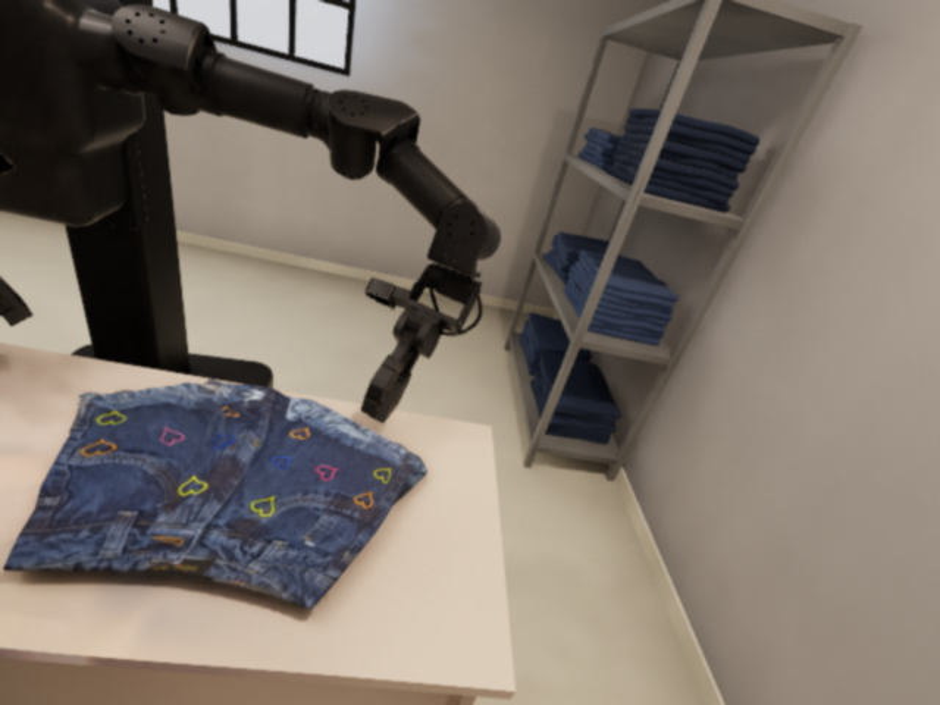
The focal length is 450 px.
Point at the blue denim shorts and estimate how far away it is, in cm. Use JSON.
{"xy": [116, 475], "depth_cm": 53.8}
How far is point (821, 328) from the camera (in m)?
1.090
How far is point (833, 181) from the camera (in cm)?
113.5
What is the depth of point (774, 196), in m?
1.325
